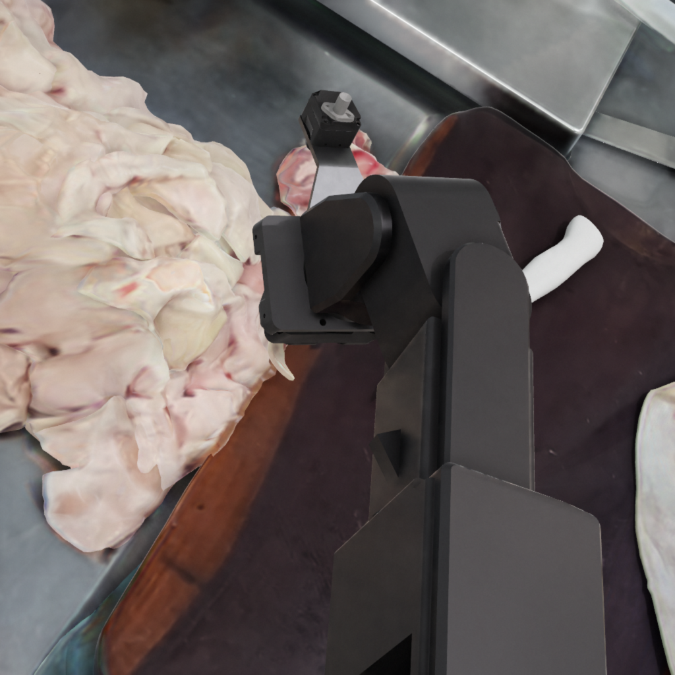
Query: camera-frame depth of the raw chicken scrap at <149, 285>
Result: The raw chicken scrap at <149, 285> sits about 102.2 centimetres away.
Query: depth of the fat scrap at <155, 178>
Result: The fat scrap at <155, 178> sits about 105.5 centimetres away.
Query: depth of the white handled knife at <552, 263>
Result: The white handled knife at <552, 263> sits about 124.3 centimetres away.
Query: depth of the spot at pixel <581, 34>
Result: The spot at pixel <581, 34> sits about 141.5 centimetres away.
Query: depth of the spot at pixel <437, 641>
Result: The spot at pixel <437, 641> sits about 60.8 centimetres away.
